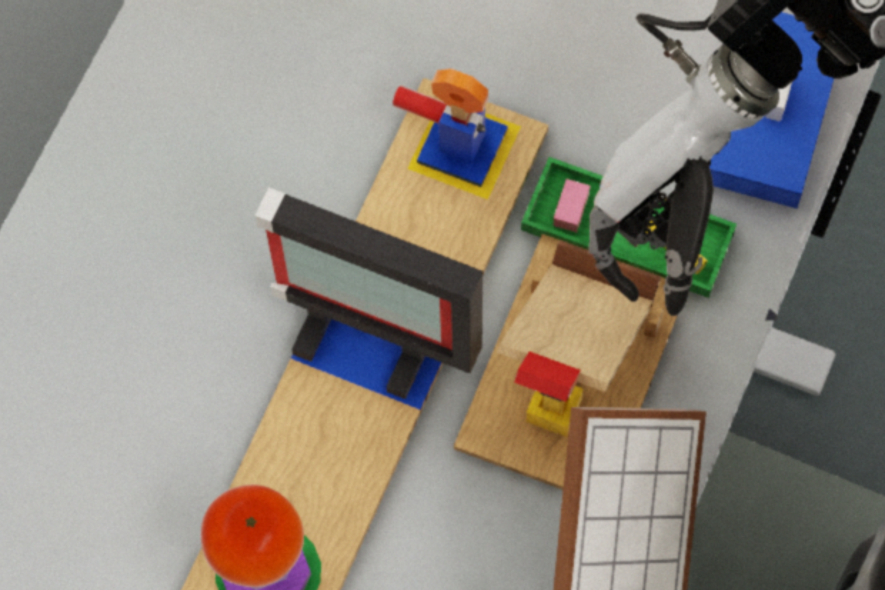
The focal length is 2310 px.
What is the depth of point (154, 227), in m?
1.85
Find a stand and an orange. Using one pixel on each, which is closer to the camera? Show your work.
Stand: pixel (448, 135), depth: about 181.7 cm
Orange: pixel (240, 540), depth: about 162.8 cm
Comparison: 162.8 < 181.7
Closer to the camera: orange
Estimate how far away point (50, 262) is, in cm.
183.8
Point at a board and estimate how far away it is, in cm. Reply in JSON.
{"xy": [647, 537], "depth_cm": 161.6}
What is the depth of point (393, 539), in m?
1.77
